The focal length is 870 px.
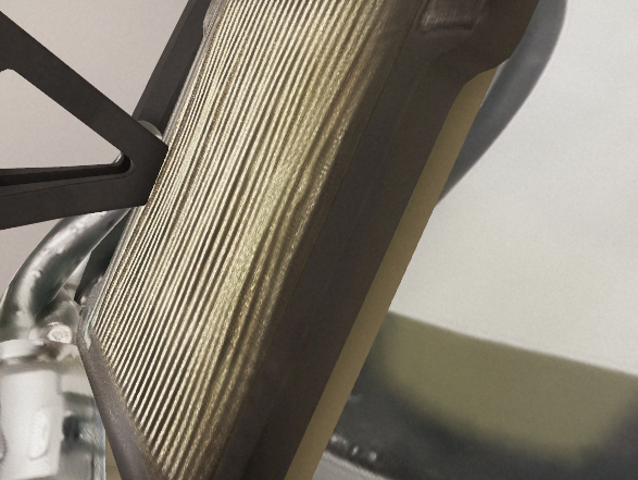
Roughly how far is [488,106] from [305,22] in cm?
8.6

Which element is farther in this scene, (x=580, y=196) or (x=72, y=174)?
(x=72, y=174)

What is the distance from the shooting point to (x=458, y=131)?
0.523 ft

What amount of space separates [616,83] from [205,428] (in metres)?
0.143

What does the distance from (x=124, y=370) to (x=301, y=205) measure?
0.086 metres

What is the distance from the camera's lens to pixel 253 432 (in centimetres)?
15.0

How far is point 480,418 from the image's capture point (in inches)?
8.55

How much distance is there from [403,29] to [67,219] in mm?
304

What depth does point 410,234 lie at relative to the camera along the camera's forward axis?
0.528 ft

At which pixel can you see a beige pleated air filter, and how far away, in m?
(209, 331), 0.182 m

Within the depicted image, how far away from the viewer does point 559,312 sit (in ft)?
0.683

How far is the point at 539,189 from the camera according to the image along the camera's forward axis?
23.1cm

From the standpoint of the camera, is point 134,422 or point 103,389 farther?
point 103,389

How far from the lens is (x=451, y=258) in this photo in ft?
0.793

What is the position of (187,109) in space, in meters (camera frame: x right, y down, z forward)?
(-0.039, -0.039, 0.255)

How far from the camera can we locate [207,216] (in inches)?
8.17

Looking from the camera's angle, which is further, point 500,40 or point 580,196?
point 580,196

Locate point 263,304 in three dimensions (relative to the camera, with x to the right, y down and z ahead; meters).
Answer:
(-0.010, 0.012, 0.163)
